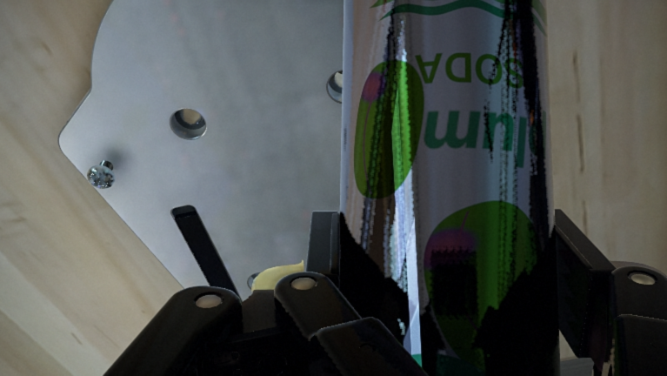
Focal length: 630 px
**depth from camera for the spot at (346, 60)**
15.8 centimetres

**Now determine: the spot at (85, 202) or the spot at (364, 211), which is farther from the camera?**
The spot at (85, 202)

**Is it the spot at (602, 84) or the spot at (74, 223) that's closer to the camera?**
The spot at (602, 84)

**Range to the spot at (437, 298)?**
13.0 centimetres

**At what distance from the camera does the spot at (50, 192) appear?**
32.7 centimetres

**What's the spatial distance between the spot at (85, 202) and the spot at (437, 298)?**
25.4 centimetres

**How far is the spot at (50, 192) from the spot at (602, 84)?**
28.0 centimetres

